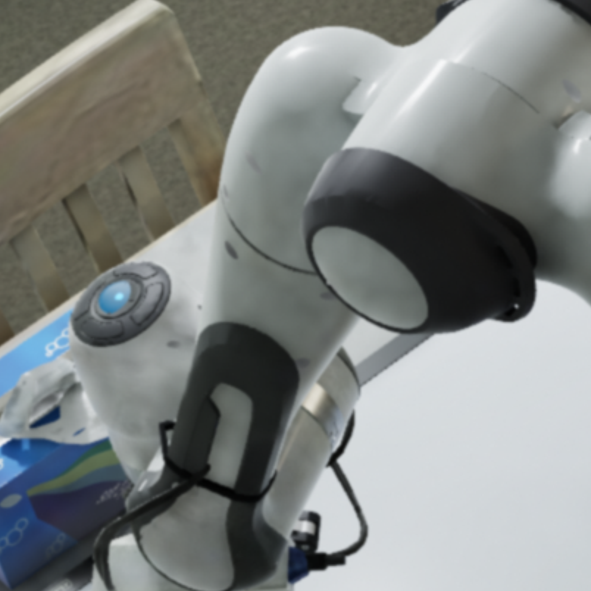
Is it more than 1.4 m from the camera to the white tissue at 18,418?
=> yes
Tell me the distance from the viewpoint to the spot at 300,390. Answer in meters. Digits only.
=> 1.58
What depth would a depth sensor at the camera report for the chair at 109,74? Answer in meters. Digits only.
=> 2.40
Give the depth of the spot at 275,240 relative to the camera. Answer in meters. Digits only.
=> 1.50
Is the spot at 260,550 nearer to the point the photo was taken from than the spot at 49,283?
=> yes
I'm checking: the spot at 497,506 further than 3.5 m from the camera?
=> no
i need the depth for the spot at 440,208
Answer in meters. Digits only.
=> 1.34
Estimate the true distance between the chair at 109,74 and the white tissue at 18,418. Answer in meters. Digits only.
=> 0.43
